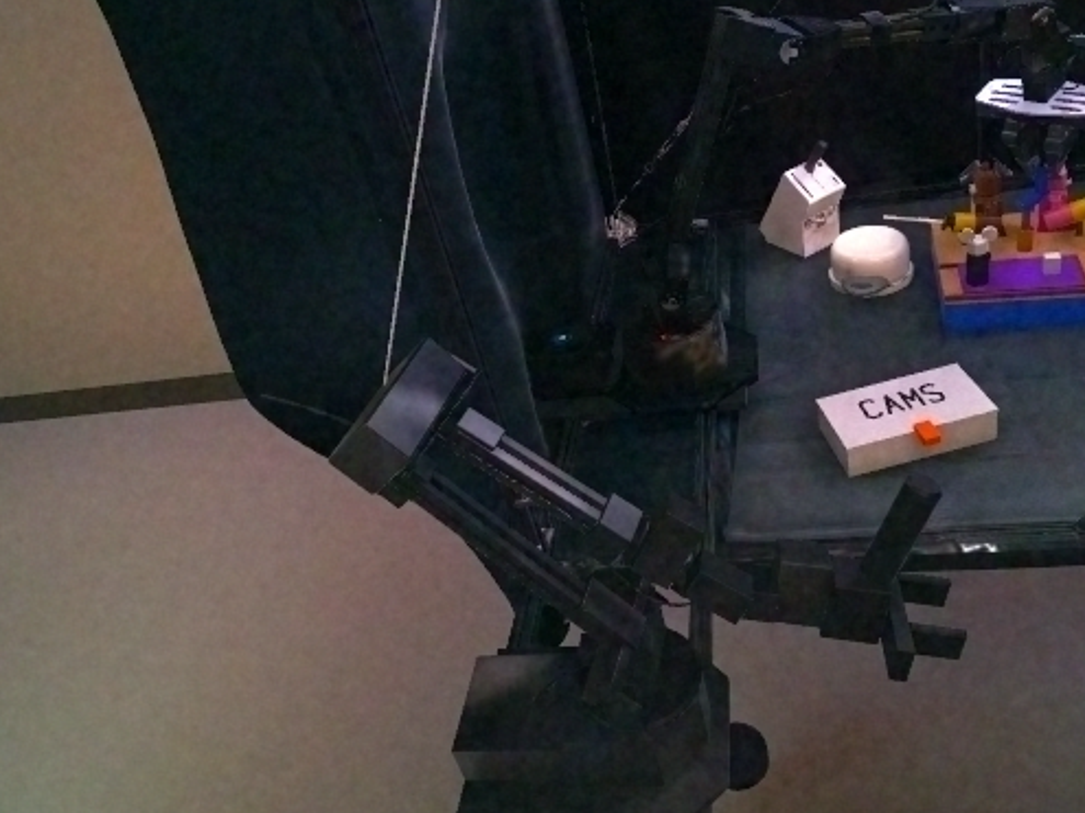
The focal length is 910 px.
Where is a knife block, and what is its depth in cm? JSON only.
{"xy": [801, 200], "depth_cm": 132.1}
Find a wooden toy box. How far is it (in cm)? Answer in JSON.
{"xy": [1029, 268], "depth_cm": 113.9}
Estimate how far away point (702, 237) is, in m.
1.51
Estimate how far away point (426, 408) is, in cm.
59.8
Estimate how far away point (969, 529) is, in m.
0.88
